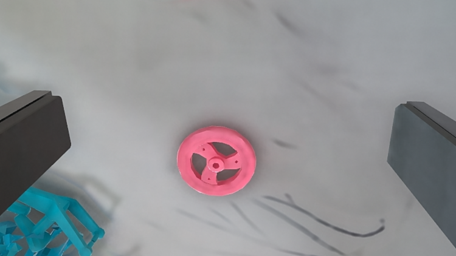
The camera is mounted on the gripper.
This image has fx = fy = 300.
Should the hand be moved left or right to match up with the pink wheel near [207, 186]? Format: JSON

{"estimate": "left"}

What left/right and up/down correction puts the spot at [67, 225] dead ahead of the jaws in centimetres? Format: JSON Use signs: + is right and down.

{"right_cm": -6, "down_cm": 5}

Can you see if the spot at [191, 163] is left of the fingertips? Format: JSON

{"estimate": true}

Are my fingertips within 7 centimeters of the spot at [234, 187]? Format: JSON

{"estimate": true}

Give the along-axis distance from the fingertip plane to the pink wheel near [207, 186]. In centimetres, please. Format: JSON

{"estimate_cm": 3}

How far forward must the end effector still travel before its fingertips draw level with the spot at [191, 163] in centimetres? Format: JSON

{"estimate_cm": 3}

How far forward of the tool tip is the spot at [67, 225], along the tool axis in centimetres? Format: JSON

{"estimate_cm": 2}

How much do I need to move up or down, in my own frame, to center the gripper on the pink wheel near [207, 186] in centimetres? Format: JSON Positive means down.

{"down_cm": 4}

